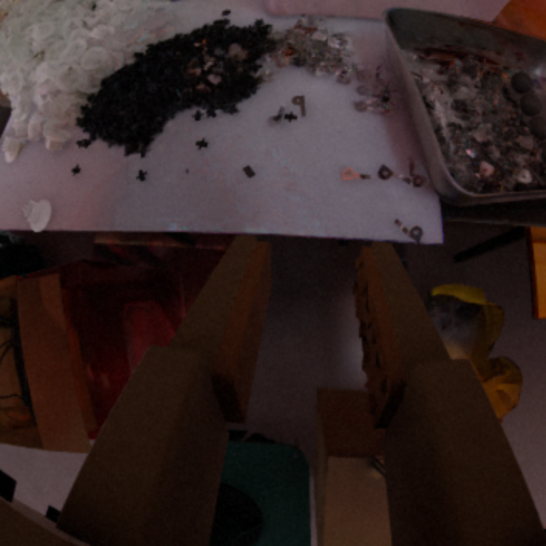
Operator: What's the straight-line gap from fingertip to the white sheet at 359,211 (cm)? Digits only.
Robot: 17
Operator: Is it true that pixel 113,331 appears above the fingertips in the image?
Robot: no
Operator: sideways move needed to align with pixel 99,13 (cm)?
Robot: left 26
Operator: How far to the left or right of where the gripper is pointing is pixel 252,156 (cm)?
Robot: left 5
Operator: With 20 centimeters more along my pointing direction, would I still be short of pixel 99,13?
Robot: yes
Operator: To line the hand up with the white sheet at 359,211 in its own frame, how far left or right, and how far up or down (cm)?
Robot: right 3 and down 5
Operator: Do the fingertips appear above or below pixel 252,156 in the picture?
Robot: below
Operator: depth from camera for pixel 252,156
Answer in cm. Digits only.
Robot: 23
